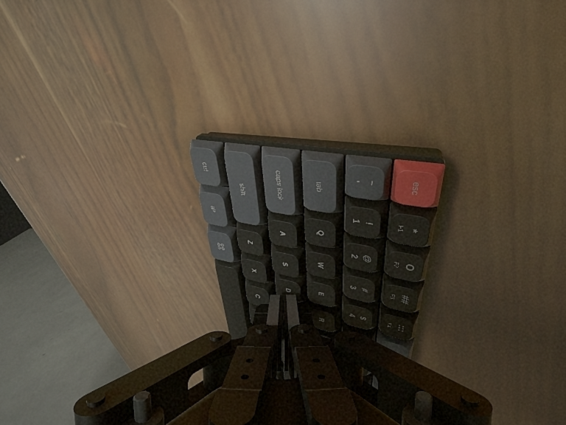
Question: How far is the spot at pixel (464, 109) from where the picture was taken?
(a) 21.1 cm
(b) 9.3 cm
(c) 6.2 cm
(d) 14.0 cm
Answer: d

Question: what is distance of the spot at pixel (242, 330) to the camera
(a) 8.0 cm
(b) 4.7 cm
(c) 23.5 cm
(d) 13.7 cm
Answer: c

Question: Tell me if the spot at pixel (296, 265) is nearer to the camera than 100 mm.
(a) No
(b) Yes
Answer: a

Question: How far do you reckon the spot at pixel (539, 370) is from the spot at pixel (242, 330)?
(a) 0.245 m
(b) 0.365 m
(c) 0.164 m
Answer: c

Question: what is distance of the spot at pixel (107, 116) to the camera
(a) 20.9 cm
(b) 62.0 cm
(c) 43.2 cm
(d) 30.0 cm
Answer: a

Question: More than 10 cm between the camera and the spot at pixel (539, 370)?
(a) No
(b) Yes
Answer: b

